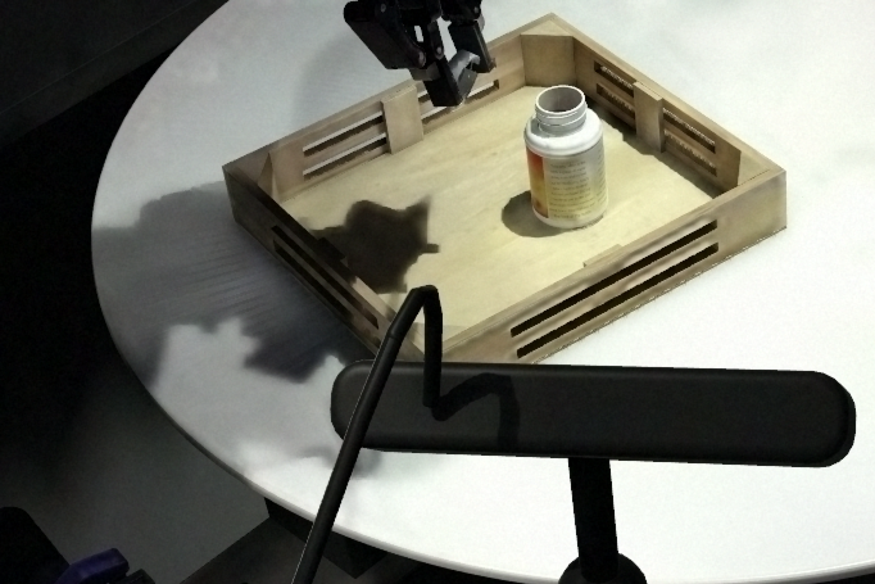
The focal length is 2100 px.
For a 0.074 feet opening, is the bottle at pixel (x=557, y=168) narrow enough? True or false? false
